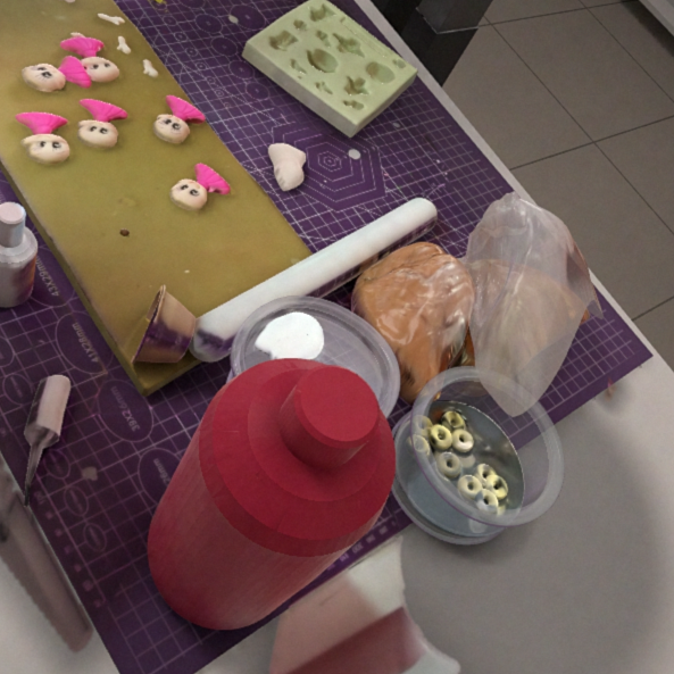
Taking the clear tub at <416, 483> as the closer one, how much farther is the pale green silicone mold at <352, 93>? 18.6 centimetres
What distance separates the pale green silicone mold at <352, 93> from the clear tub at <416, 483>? 33.6 centimetres
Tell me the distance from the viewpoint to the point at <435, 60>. 109.5 centimetres
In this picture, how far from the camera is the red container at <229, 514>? 31.1 centimetres
